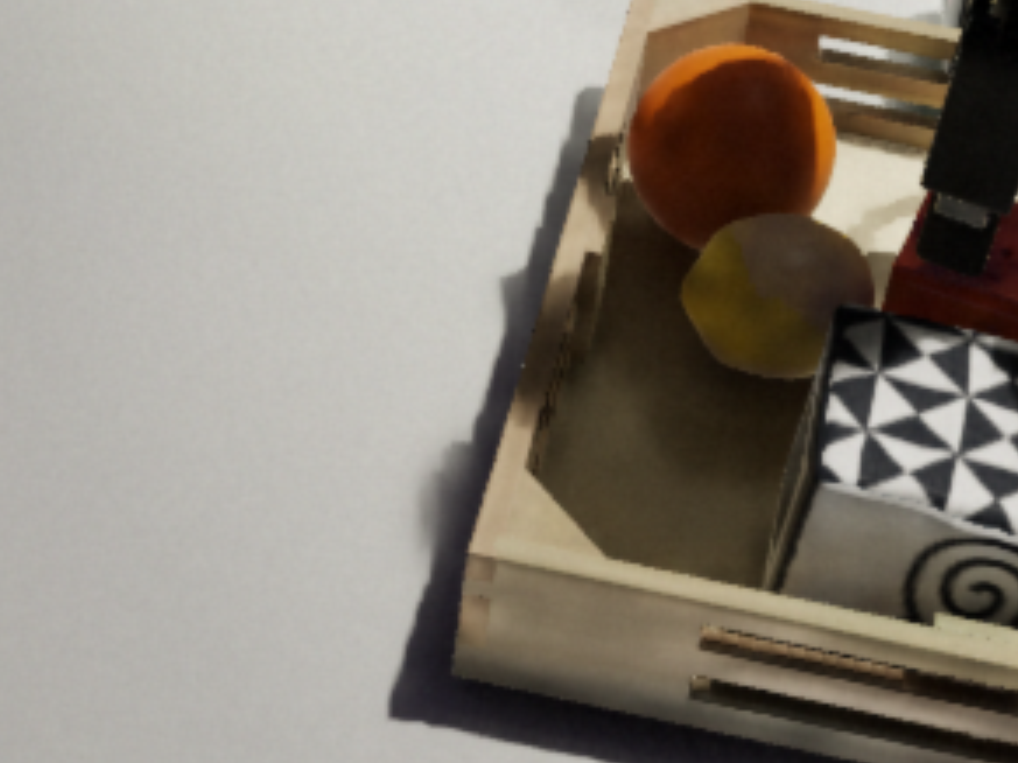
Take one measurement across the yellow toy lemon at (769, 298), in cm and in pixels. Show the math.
True span ≈ 5.5 cm
Edges: (717, 356), (832, 228)
Apparent span = √((832 - 717)² + (356 - 228)²) = 172 px
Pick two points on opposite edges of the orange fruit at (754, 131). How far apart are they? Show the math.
True span ≈ 6.9 cm
Edges: (629, 172), (828, 108)
Apparent span = √((828 - 629)² + (172 - 108)²) = 209 px
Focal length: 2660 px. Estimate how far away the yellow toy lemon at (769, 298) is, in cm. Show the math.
Distance from the camera = focal length · true span / apparent span = 2660 · 5.5 / 172 = 85.1 cm
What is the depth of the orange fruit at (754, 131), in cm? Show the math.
Distance from the camera = focal length · true span / apparent span = 2660 · 6.9 / 209 = 87.8 cm
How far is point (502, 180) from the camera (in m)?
0.93
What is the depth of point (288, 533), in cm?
79.0
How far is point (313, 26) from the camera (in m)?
0.99
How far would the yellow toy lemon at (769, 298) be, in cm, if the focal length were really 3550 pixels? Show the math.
Distance from the camera = focal length · true span / apparent span = 3550 · 5.5 / 172 = 113.5 cm
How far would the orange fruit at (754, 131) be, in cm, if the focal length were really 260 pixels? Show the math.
Distance from the camera = focal length · true span / apparent span = 260 · 6.9 / 209 = 8.6 cm
